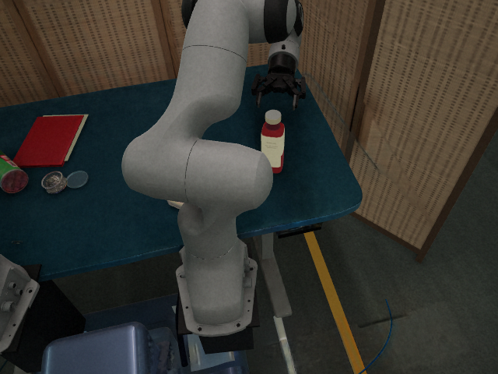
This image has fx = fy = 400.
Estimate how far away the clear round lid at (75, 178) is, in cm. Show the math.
True span ≈ 5.8 cm
Opposite edges: (67, 182), (87, 175)
Span in the image = √((87 − 67)² + (182 − 175)²) = 21 px
Distance = focal length × true span / span in the image = 400 × 5.8 / 21 = 110.5 cm
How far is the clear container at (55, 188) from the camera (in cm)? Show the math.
True span ≈ 5.8 cm
Opposite edges: (45, 189), (62, 174)
Span in the image = √((62 − 45)² + (189 − 174)²) = 23 px
Distance = focal length × true span / span in the image = 400 × 5.8 / 23 = 100.9 cm
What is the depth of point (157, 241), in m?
0.983
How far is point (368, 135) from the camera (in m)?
1.497
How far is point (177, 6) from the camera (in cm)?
148.5
